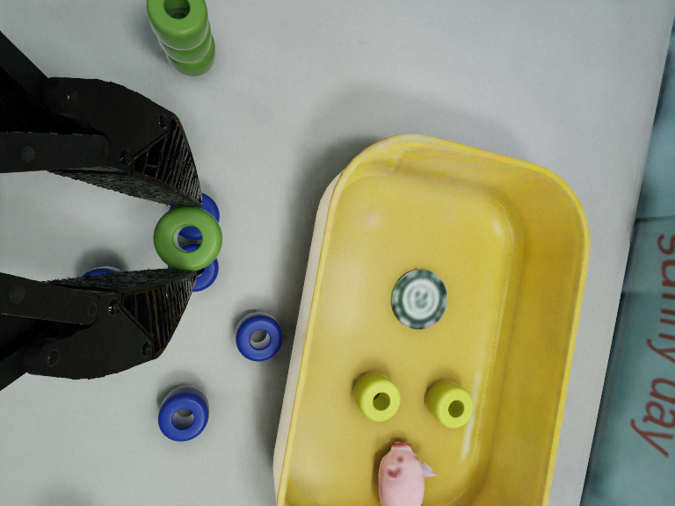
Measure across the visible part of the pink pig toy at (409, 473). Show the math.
Actual size ≈ 3.6 cm
Endpoints: (379, 473), (435, 473)
Size in pixels = 435 - 379 = 56 px
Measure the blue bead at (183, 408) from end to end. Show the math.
Actual size ≈ 3.0 cm
Endpoints: (183, 386), (183, 441)
Size in pixels = 441 - 386 = 55 px
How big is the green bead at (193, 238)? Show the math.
Actual size ≈ 2.7 cm
Endpoints: (152, 238), (222, 238)
Size in pixels = 222 - 152 = 70 px
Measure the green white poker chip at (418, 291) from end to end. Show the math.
Actual size ≈ 4.1 cm
Endpoints: (418, 268), (418, 329)
Size in pixels = 329 - 268 = 61 px
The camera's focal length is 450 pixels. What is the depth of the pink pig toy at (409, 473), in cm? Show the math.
Distance = focal length · actual size / size in pixels = 450 · 3.6 / 56 = 28.9 cm
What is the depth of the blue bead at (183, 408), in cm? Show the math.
Distance = focal length · actual size / size in pixels = 450 · 3.0 / 55 = 24.5 cm
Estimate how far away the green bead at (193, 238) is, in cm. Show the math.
Distance = focal length · actual size / size in pixels = 450 · 2.7 / 70 = 17.4 cm
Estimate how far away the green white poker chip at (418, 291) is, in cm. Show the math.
Distance = focal length · actual size / size in pixels = 450 · 4.1 / 61 = 30.2 cm
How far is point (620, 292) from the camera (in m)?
0.353
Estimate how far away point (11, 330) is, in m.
0.105
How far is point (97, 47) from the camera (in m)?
0.255
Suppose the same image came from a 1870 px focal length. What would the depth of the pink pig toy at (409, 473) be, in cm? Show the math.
Distance = focal length · actual size / size in pixels = 1870 · 3.6 / 56 = 120.2 cm
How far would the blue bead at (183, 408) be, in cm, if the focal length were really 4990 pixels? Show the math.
Distance = focal length · actual size / size in pixels = 4990 · 3.0 / 55 = 272.2 cm
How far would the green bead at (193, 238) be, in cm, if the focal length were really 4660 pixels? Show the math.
Distance = focal length · actual size / size in pixels = 4660 · 2.7 / 70 = 179.7 cm
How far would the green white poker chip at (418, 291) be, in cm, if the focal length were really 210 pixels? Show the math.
Distance = focal length · actual size / size in pixels = 210 · 4.1 / 61 = 14.1 cm
